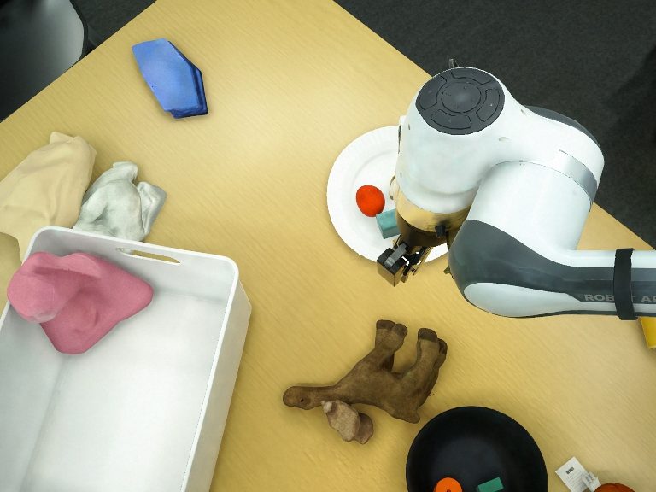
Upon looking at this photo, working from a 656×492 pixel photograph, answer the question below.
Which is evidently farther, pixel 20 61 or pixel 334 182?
pixel 20 61

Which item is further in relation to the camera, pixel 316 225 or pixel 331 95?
pixel 331 95

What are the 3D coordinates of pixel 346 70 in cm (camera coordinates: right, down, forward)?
(3.0, -28.7, 119.9)

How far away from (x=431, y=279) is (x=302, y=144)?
0.298 m

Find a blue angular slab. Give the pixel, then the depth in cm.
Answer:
(166, 78), 119.9 cm

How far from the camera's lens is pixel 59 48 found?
1.513 m

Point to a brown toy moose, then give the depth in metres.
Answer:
[430, 354], 0.956 metres

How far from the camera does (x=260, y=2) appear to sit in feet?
4.148

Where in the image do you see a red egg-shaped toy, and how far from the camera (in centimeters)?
(368, 207), 106.3 centimeters

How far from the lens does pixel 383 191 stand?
111.0cm

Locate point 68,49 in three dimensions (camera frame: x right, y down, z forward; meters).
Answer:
(-0.543, -0.413, 1.536)

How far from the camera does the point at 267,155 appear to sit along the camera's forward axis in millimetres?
1151

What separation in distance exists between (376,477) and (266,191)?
45.0cm

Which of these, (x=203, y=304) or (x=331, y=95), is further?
(x=331, y=95)

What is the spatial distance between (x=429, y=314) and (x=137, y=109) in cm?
58.1

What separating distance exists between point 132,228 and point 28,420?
0.306m

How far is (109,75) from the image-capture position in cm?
123.1

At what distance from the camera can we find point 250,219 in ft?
3.651

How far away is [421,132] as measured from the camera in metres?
0.606

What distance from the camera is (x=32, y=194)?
1.058 meters
